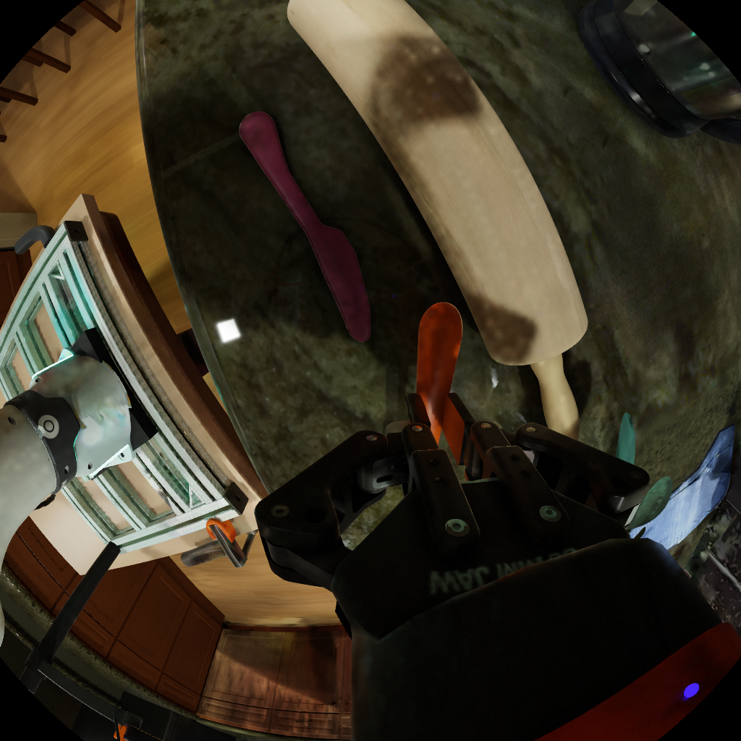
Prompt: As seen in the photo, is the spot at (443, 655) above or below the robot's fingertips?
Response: below

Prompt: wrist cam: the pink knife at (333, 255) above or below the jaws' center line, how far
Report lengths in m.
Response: 0.080 up

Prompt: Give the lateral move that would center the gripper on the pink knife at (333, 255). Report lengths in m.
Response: 0.054 to the left

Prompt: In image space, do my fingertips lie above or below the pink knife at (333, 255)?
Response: below

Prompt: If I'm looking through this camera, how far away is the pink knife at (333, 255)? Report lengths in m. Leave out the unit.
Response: 0.184

